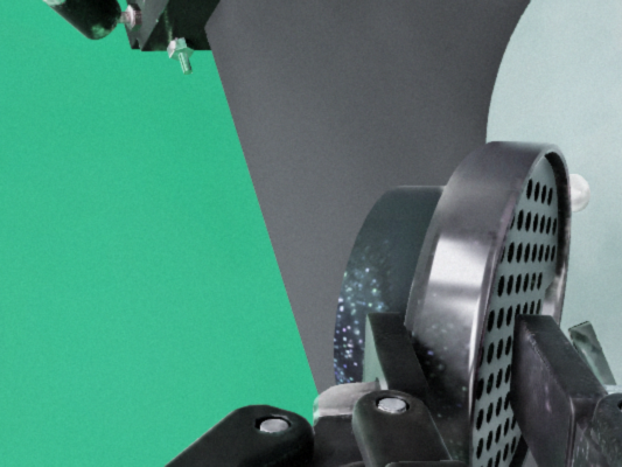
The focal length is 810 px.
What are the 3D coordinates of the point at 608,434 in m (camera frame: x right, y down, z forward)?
(0.044, 0.030, 0.120)

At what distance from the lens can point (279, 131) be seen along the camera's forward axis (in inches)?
18.88

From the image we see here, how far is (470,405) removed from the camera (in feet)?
0.503

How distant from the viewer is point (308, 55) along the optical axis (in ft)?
1.456

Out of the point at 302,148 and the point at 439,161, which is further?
the point at 302,148

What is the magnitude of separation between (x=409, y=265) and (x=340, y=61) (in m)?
0.265

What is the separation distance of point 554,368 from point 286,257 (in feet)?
1.156

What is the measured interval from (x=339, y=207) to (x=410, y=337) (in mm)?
283

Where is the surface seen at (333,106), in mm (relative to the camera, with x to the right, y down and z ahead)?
(12, -68, 431)

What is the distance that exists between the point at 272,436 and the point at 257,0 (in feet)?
1.320

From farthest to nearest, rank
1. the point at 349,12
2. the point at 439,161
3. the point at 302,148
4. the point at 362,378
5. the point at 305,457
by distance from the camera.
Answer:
the point at 302,148
the point at 349,12
the point at 439,161
the point at 362,378
the point at 305,457

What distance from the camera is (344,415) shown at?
0.438ft

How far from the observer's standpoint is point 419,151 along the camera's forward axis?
379 millimetres

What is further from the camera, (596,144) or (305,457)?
(596,144)

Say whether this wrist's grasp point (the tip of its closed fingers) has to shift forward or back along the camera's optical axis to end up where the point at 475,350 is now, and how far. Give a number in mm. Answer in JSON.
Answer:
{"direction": "back", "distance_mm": 20}

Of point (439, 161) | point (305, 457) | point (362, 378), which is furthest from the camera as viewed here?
point (439, 161)

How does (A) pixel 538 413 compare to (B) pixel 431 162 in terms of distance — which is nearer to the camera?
(A) pixel 538 413

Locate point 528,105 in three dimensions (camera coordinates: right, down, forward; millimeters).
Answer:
(79, -46, 294)

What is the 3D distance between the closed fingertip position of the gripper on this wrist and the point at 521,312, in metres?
0.030

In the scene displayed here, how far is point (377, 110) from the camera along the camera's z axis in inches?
15.78

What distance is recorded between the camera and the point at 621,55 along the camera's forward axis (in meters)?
0.260

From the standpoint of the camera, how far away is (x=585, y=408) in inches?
5.31

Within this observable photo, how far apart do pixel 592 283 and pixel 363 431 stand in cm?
18.6

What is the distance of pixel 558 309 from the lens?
0.230 meters

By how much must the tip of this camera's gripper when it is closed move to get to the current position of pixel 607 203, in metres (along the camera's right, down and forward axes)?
(0.068, -0.036, 0.099)

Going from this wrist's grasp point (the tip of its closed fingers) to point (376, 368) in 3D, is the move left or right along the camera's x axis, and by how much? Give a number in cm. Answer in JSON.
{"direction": "left", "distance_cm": 1.9}

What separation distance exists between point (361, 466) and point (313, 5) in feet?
1.154
